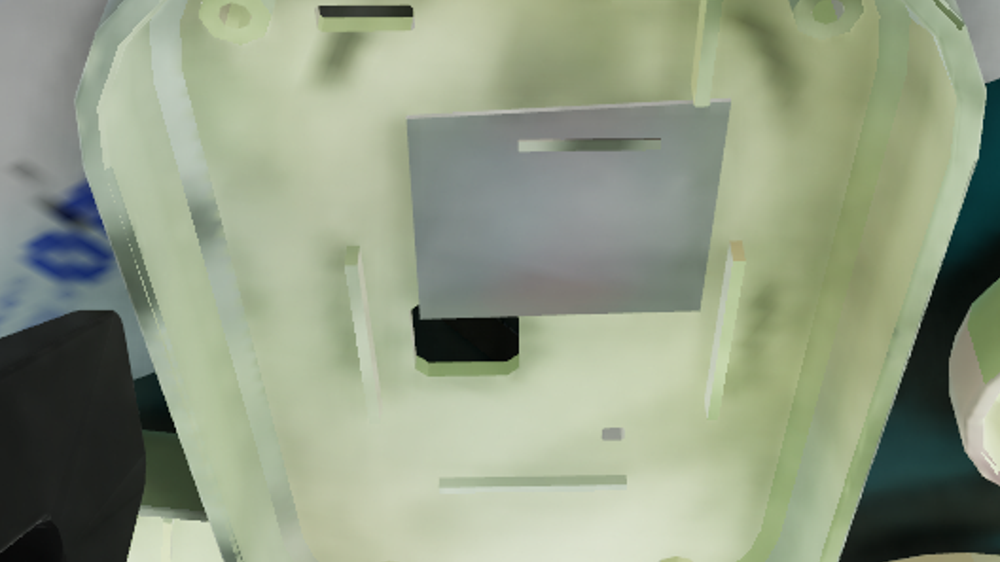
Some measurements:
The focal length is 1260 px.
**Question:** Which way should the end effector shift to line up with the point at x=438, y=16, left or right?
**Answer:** left

